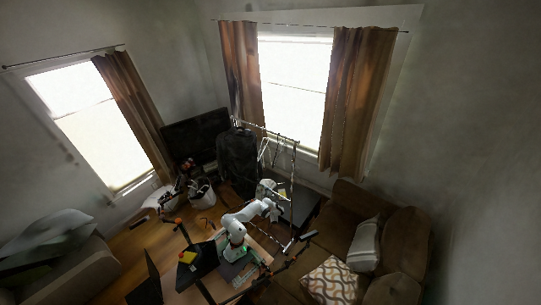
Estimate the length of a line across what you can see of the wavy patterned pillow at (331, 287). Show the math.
Actual size ≈ 39.8 cm
Endpoints: (316, 301), (352, 271)
Size in pixels = √((352 − 316)² + (301 − 271)²) = 47 px
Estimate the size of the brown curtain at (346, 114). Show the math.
Actual size ≈ 155.2 cm
Endpoints: (333, 174), (366, 26)
Size in pixels = √((366 − 333)² + (174 − 26)²) = 152 px
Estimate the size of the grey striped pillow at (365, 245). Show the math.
Actual size ≈ 56.3 cm
Endpoints: (359, 271), (373, 217)
Size in pixels = √((373 − 359)² + (271 − 217)²) = 56 px
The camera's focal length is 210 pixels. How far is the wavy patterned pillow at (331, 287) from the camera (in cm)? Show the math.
Depth = focal length × actual size / size in pixels = 210 × 39.8 / 47 = 177.8 cm
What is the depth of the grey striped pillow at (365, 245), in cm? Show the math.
Depth = focal length × actual size / size in pixels = 210 × 56.3 / 56 = 211.1 cm
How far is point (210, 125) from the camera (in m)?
3.099
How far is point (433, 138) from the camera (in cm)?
194.5
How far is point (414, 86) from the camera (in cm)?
181.5
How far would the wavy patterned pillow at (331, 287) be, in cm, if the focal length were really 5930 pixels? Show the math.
Depth = focal length × actual size / size in pixels = 5930 × 39.8 / 47 = 5021.6 cm
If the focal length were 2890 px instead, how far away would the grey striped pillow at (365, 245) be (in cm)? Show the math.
Depth = focal length × actual size / size in pixels = 2890 × 56.3 / 56 = 2905.5 cm
